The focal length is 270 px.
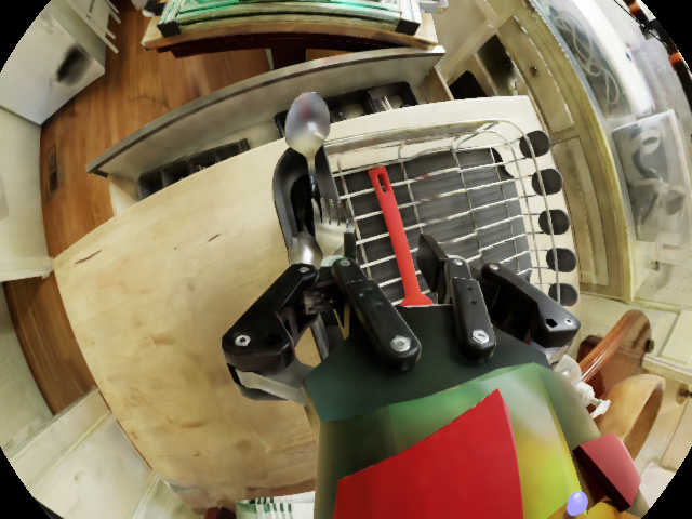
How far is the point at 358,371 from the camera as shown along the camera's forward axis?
0.07m

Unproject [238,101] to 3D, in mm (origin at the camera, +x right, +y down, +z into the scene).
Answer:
(-199, -294, 416)

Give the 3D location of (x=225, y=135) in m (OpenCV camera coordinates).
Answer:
(-0.272, -0.279, 0.526)

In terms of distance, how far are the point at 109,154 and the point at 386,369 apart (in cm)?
58.5

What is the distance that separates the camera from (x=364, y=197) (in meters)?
0.36

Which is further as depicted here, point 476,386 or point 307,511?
point 307,511

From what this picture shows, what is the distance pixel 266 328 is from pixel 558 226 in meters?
0.42

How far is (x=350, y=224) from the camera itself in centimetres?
21.8

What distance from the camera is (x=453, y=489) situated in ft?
0.08

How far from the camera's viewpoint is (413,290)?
34.8 cm

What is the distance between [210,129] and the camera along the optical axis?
46.8 centimetres

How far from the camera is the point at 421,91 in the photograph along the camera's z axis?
1.942 ft

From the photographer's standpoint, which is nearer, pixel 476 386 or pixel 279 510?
pixel 476 386

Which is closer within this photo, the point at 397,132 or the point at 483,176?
the point at 397,132

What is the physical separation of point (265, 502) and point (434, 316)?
1.447 ft

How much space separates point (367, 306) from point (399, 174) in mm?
325

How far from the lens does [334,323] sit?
32.8cm
